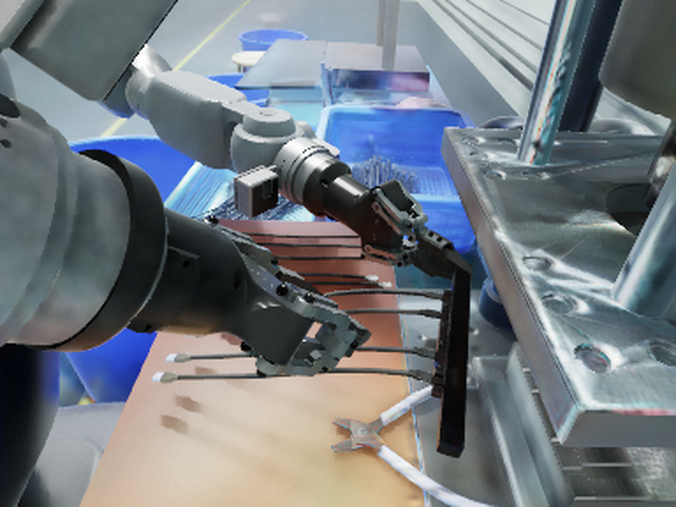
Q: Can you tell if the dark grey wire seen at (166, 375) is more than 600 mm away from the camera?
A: No
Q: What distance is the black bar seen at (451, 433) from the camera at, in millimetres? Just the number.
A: 292
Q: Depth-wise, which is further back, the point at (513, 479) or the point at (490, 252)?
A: point at (513, 479)
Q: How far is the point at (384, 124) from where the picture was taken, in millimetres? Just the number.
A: 1092
